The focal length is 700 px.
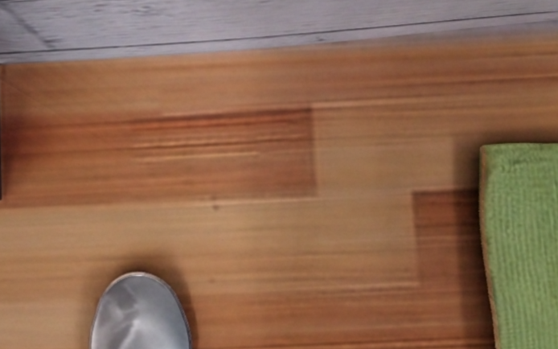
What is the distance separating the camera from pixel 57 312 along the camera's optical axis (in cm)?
22.6

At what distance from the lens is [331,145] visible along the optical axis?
232mm

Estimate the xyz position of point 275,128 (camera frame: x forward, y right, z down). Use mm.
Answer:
(232, -1, -15)

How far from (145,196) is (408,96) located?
0.093 meters

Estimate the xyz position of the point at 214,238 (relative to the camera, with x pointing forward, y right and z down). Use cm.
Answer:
(22.9, -2.1, 2.1)

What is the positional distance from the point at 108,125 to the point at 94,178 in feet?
0.060

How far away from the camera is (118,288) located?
218 mm

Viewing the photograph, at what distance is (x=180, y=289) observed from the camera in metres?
0.228

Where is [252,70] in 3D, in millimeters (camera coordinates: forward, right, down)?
(233, -9, -35)

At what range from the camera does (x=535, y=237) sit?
224mm

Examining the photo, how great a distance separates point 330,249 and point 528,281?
2.41 inches

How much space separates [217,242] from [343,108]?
0.199 ft

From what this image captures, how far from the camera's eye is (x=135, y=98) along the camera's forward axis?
23.2cm

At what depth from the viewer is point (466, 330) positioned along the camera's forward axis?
22.9 cm

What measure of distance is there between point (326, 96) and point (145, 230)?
75 mm

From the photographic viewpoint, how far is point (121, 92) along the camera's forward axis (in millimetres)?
232

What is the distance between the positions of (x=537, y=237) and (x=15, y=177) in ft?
0.556

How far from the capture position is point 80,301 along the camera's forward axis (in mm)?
226
